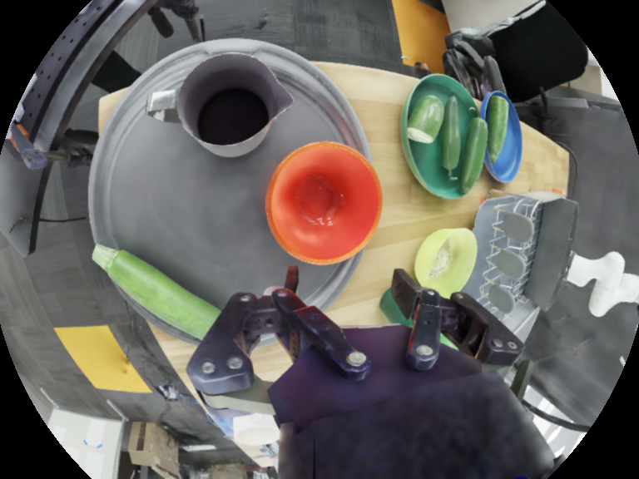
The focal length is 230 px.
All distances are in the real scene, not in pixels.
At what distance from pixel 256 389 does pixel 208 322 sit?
0.175m

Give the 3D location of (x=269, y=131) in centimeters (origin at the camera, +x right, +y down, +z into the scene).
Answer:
(-5.1, -10.9, 20.8)

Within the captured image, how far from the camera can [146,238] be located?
195 mm

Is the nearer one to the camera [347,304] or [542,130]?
[347,304]

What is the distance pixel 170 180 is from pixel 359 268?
0.247 meters

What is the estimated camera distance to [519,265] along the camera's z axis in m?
0.241

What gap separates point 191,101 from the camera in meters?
0.139

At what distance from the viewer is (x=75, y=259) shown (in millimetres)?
688

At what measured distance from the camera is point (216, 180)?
20.6 centimetres

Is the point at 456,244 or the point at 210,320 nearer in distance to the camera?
the point at 210,320

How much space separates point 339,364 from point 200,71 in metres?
0.187

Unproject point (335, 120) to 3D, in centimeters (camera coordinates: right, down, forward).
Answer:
(1.8, -12.8, 22.3)

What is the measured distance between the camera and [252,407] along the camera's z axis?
0.061 meters

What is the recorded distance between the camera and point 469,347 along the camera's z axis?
96 millimetres

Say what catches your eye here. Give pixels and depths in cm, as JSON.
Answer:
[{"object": "grey dish rack", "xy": [506, 262], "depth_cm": 26.7}, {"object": "metallic jug", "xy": [210, 105], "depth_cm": 17.9}, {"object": "red bowl", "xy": [334, 209], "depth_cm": 24.9}, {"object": "long green zucchini", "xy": [133, 269], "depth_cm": 17.1}, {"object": "lime-green bowl", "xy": [466, 256], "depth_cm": 32.5}, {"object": "long green vegetable", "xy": [468, 179], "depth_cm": 27.8}]

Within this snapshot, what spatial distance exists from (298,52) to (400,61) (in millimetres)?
586

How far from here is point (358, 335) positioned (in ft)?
0.292

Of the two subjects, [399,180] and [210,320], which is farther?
[399,180]
